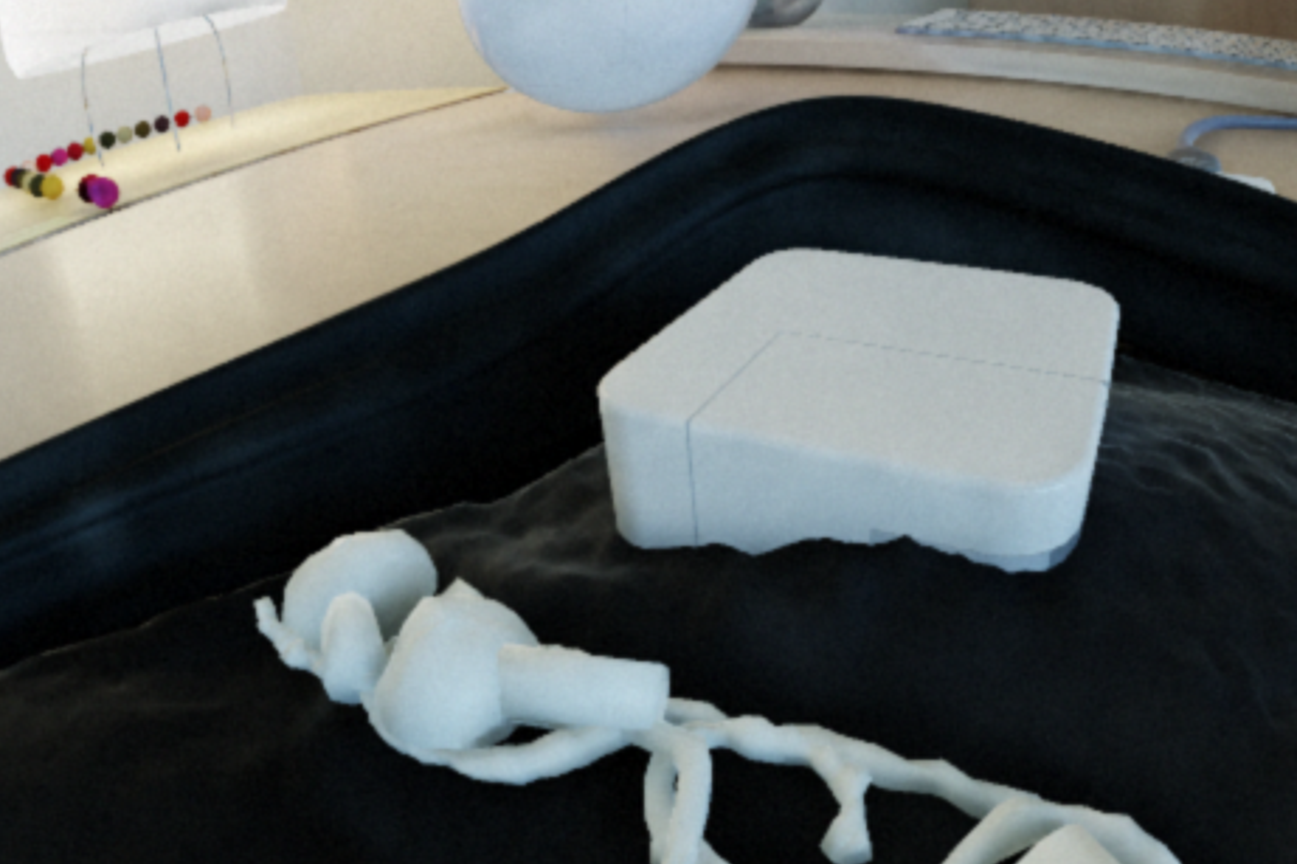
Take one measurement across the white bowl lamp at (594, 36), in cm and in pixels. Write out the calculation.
Actual size ~ 12.6 cm
Edges: (473, 45), (745, 26)
Apparent size = sqrt((745 - 473)**2 + (45 - 26)**2) = 273 px
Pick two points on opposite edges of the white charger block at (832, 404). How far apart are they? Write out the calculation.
Actual size ~ 4.3 cm
Edges: (599, 390), (1102, 422)
Apparent size = sqrt((1102 - 599)**2 + (422 - 390)**2) = 504 px
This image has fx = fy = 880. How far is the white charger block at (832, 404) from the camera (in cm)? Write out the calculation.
Distance = focal length * actual size / apparent size = 880 * 4.3 / 504 = 7.5 cm
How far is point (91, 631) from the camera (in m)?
0.073
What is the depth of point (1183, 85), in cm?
39.4
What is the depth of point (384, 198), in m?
0.300
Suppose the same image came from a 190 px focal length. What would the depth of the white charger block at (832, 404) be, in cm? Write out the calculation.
Distance = focal length * actual size / apparent size = 190 * 4.3 / 504 = 1.6 cm
